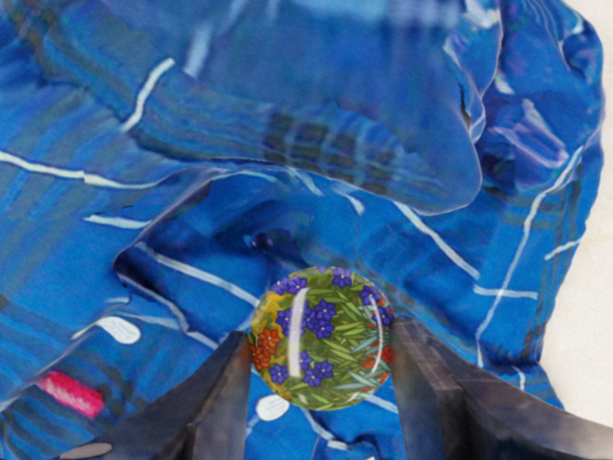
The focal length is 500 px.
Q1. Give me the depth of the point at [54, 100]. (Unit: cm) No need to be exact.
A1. Around 17 cm.

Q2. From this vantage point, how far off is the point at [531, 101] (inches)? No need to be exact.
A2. Somewhere near 9 in.

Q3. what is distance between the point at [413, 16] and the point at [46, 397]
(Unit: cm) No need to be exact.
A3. I'd say 22 cm.

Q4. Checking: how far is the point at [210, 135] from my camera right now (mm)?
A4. I'd estimate 175 mm.

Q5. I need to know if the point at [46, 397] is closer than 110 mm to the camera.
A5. No.

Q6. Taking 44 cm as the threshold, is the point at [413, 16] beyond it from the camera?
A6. No.

